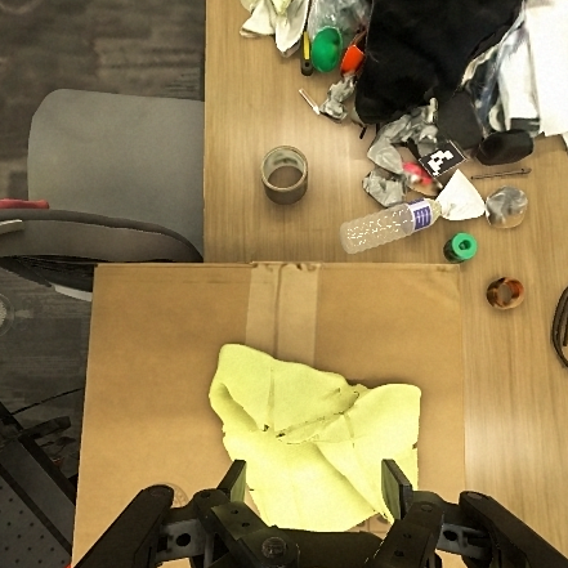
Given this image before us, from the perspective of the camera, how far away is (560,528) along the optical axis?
15.13 inches

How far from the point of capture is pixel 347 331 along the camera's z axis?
261mm

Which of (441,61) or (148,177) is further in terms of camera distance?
(148,177)

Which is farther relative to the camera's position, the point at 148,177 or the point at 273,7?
the point at 148,177

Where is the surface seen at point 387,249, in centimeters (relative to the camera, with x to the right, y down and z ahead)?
(20.2, -5.4, 54.6)

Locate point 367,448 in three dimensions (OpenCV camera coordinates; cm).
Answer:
(7.1, 14.1, 21.2)

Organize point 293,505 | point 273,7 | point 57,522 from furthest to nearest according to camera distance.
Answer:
point 273,7 > point 57,522 > point 293,505

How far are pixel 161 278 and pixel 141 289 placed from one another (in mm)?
22

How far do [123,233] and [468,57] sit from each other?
65.0 centimetres

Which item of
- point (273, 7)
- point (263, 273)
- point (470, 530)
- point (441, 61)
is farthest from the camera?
point (273, 7)

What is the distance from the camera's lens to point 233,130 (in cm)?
63.9

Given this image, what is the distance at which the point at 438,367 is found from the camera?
245mm

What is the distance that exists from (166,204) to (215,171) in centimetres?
24.9

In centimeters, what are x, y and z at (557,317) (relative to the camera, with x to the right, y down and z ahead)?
(50.8, 6.9, 47.4)

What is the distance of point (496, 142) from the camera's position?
54.0 cm

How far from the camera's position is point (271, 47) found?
67.9 centimetres

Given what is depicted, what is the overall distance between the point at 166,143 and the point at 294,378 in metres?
0.780

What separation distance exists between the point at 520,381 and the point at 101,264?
0.660 m

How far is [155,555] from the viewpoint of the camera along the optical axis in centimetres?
9.2

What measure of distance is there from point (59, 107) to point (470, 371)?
3.729ft

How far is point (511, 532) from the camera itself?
71 millimetres

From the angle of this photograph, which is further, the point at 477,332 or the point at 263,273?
the point at 477,332

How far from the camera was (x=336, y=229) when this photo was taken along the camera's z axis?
566 millimetres
